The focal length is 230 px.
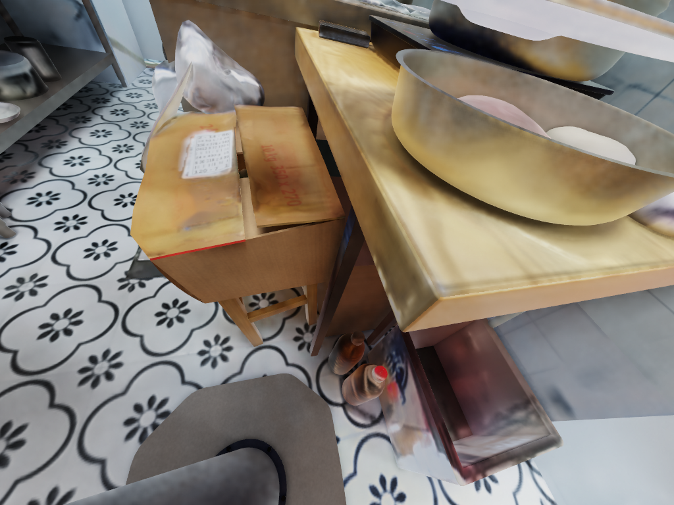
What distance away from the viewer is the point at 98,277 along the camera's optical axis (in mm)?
812

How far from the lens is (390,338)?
2.086 feet

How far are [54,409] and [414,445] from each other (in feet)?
3.021

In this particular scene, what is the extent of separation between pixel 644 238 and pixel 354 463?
0.771 metres

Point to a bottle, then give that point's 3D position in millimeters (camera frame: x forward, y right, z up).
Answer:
[348,344], at (607, 31, -246)

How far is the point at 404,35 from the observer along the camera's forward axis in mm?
327

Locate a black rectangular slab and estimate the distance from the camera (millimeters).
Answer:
(340,35), 417 millimeters

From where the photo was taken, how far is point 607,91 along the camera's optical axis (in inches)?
14.02

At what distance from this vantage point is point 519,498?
64.1cm

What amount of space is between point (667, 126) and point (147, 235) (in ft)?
2.546

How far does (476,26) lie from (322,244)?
36.5 centimetres

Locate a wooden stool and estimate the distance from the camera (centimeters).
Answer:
(234, 309), 52.8 centimeters

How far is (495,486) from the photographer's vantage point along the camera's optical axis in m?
0.647

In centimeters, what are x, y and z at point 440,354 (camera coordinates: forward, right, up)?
(81.9, 37.6, -36.9)

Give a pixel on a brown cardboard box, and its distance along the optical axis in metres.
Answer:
(227,216), 0.319 metres

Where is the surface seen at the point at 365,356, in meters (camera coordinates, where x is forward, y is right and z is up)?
(0.808, 0.102, -0.373)

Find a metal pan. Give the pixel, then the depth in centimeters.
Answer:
[512, 183], 12.9 centimeters

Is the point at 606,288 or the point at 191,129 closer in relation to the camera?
the point at 606,288

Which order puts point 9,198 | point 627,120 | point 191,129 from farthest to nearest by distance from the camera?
point 9,198, point 191,129, point 627,120

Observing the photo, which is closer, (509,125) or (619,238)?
(509,125)

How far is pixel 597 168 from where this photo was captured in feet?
0.357

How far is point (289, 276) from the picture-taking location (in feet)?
1.354
